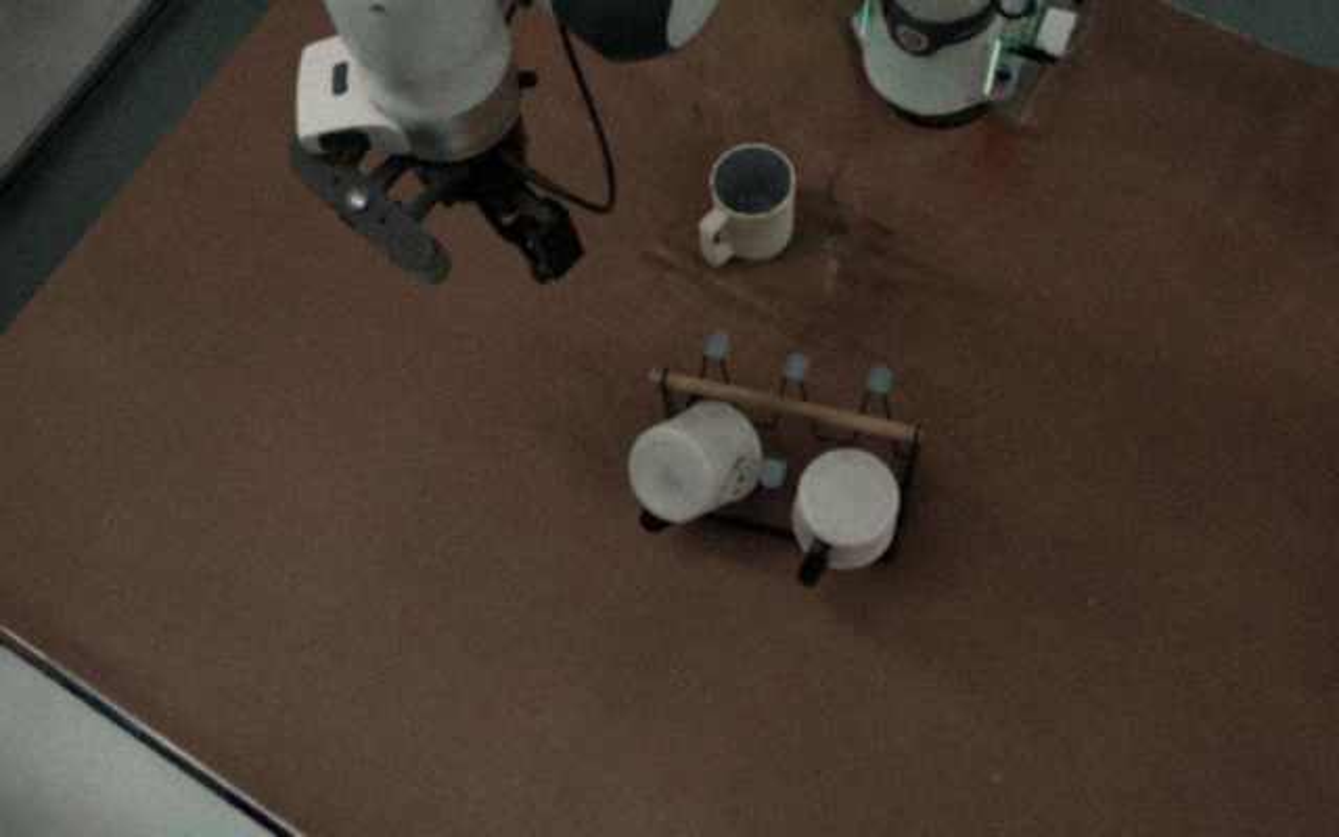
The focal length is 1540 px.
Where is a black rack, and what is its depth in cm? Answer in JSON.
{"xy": [879, 375], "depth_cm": 135.7}
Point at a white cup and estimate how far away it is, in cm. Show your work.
Location: (858, 488)
Endpoints: (793, 521), (897, 510)
Apparent span = √((897 - 793)² + (521 - 510)²) = 105 px
True span ≈ 9.6 cm
Depth = focal length × true span / apparent span = 1540 × 9.6 / 105 = 140.8 cm
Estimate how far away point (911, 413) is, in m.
1.505
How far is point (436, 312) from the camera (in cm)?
158.9
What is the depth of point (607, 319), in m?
1.570
